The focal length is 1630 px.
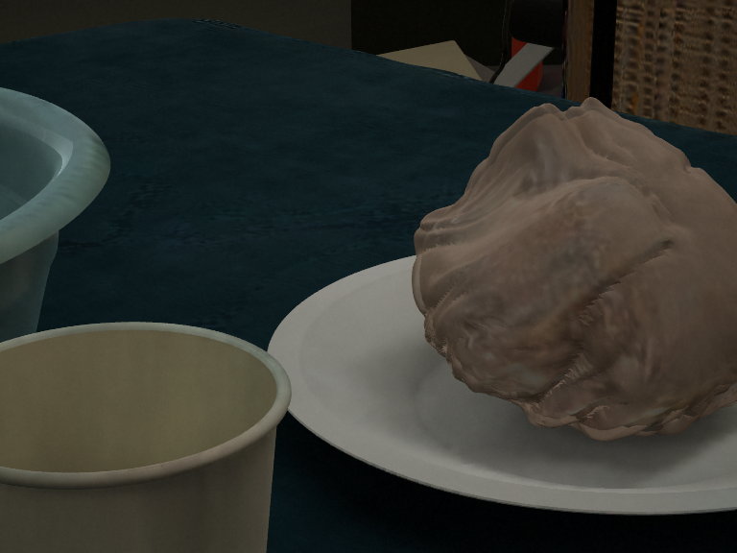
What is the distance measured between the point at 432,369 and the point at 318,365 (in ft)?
0.163

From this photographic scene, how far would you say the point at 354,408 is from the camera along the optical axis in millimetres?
484

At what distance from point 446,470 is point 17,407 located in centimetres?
12.7

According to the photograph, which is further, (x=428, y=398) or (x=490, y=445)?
(x=428, y=398)

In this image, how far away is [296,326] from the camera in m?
0.528

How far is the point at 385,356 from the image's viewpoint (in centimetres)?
53.3

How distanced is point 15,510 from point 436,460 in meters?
0.171

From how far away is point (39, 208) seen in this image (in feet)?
1.315

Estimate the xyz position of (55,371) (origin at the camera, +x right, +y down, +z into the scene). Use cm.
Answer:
(-6.9, 2.1, 35.8)

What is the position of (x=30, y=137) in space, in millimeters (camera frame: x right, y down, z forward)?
(-101, -41, 488)

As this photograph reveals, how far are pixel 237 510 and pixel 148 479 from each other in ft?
0.086

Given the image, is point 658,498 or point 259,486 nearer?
point 259,486

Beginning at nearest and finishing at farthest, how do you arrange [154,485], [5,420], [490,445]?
[154,485]
[5,420]
[490,445]

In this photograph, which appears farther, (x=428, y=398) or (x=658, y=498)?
(x=428, y=398)

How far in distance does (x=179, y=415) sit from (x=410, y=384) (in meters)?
0.172

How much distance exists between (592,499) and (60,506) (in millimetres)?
165

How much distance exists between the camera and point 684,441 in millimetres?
487

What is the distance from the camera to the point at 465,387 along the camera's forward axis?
525mm

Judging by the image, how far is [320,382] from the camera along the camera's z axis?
1.617 feet

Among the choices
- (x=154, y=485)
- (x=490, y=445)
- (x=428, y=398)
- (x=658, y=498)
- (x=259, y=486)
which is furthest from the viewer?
(x=428, y=398)

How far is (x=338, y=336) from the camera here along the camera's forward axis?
531 millimetres

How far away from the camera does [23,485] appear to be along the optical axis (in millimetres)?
294

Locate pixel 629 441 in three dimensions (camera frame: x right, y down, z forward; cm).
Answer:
(7.8, 4.9, 48.7)
